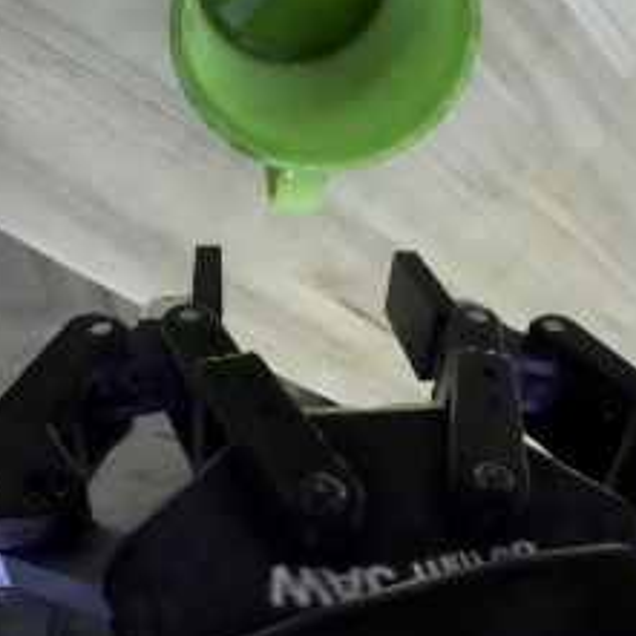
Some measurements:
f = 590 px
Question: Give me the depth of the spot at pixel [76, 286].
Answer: ~118 cm

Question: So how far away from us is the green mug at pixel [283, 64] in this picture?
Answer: ~22 cm

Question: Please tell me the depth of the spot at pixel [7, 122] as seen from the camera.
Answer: ~23 cm

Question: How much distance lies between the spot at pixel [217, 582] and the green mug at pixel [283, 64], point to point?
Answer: ~20 cm

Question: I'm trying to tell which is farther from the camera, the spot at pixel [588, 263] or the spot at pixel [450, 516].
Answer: the spot at pixel [588, 263]

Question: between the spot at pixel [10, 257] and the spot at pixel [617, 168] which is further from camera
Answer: the spot at pixel [10, 257]

